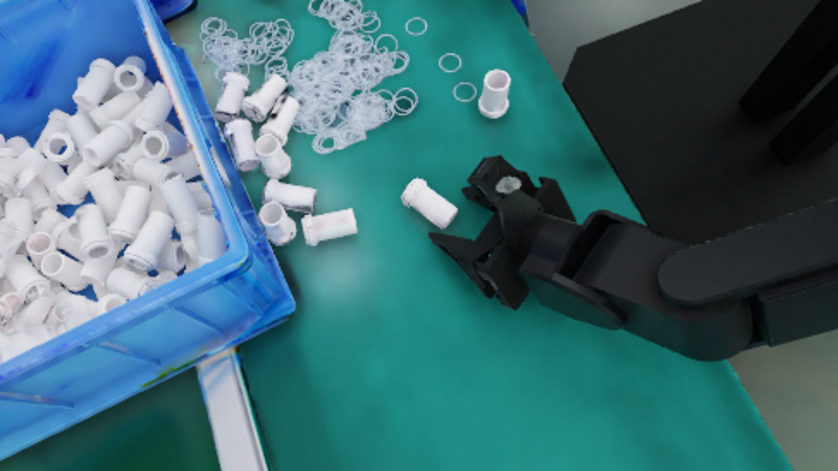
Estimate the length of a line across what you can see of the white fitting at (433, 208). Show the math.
True size: about 5.6 cm
Endpoints: (407, 186), (450, 222)
Apparent size = sqrt((450 - 407)^2 + (222 - 186)^2) = 56 px
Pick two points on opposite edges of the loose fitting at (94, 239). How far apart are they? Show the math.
True size: about 5.5 cm
Endpoints: (88, 204), (99, 261)
Apparent size = sqrt((99 - 88)^2 + (261 - 204)^2) = 58 px
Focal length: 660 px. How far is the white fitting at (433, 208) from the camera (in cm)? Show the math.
Depth = focal length * true size / apparent size = 660 * 5.6 / 56 = 66.0 cm
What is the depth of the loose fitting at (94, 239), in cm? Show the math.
Depth = focal length * true size / apparent size = 660 * 5.5 / 58 = 62.6 cm
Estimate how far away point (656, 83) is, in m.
1.25
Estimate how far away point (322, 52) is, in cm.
72.7
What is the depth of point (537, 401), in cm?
56.8
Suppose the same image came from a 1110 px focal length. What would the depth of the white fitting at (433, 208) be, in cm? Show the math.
Depth = focal length * true size / apparent size = 1110 * 5.6 / 56 = 111.0 cm
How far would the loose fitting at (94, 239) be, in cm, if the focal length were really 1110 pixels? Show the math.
Depth = focal length * true size / apparent size = 1110 * 5.5 / 58 = 105.3 cm
